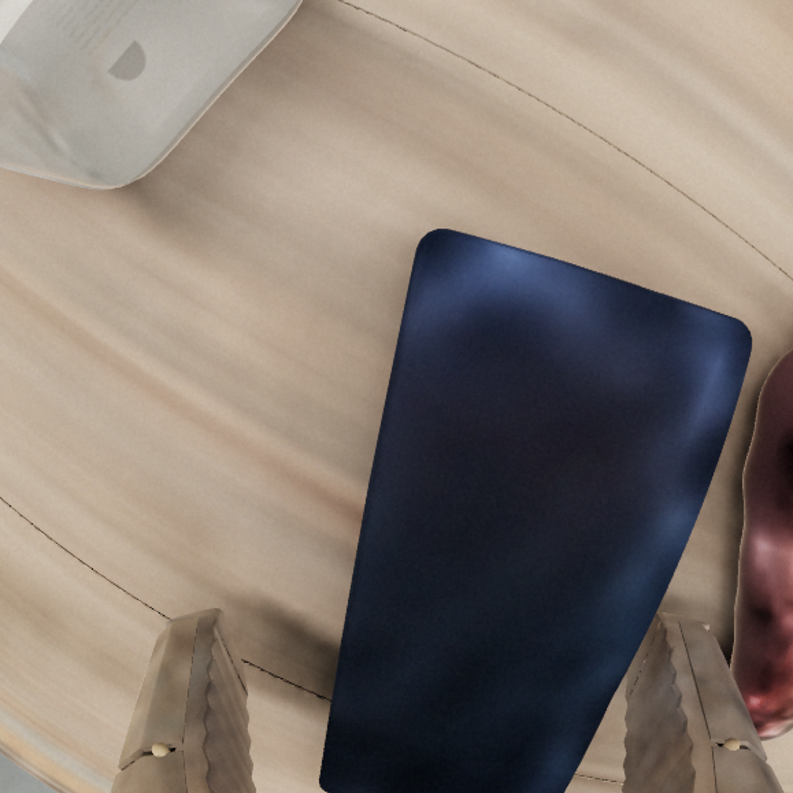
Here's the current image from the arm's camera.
The gap between the jaw tips and the surface at (159, 512) is about 7 centimetres.
